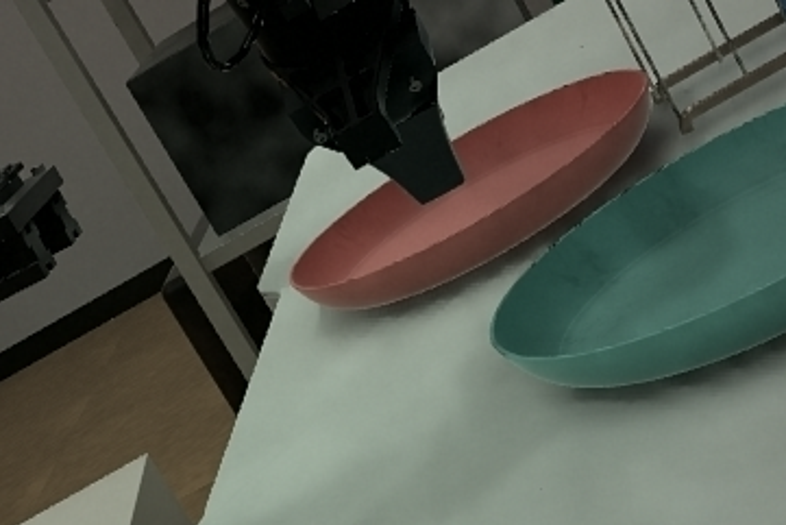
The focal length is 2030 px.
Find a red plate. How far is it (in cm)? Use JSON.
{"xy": [541, 140], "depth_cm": 107.0}
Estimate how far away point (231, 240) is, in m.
2.78
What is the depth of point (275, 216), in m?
2.75
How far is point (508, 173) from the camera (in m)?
1.06
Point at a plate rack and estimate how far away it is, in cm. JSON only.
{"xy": [747, 83], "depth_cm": 93.7}
